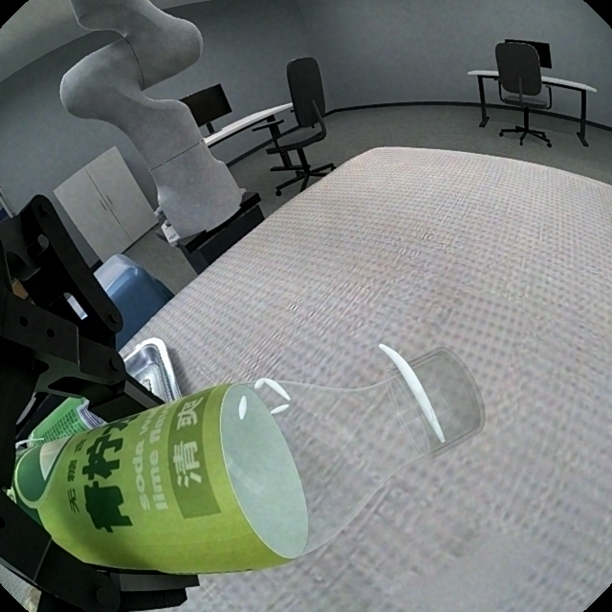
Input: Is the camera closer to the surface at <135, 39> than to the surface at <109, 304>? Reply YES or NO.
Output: NO
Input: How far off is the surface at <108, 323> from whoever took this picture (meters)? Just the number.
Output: 0.084
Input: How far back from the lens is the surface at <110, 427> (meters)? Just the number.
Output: 0.069
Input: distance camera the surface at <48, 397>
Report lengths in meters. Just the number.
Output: 0.313
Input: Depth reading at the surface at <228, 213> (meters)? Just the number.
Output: 0.462
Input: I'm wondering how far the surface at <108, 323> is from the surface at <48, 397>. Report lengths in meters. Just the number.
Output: 0.443
